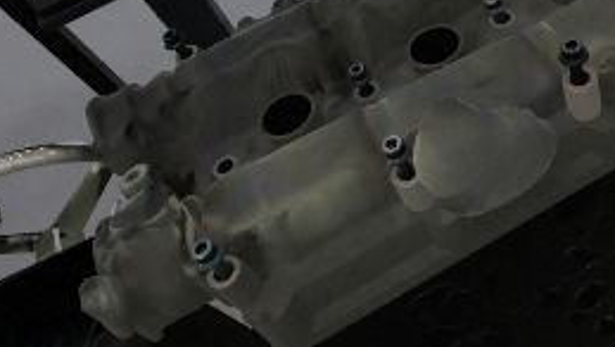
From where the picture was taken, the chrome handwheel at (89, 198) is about 0.524 meters away.
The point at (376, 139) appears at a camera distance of 0.288 meters.
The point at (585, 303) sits 0.389 meters from the camera.
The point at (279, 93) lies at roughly 0.356 meters from the camera.
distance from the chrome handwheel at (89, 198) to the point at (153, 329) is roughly 0.240 meters
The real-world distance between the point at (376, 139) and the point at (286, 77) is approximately 0.085 meters.
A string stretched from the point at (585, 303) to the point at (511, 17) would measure 0.182 meters.
